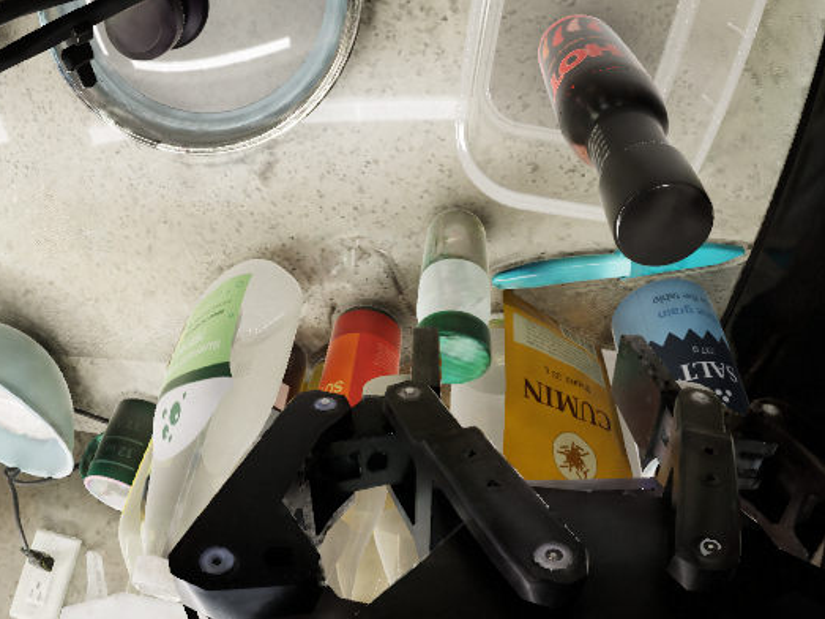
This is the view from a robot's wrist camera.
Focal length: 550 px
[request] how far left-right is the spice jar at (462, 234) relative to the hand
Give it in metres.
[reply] left: 0.012
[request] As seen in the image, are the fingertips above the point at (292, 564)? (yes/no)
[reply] Yes
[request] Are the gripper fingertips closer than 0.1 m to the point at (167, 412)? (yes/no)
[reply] No
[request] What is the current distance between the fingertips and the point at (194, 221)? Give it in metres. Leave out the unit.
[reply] 0.291
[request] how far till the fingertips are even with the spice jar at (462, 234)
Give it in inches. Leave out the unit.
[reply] 6.6
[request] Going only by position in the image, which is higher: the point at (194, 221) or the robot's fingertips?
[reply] The point at (194, 221)
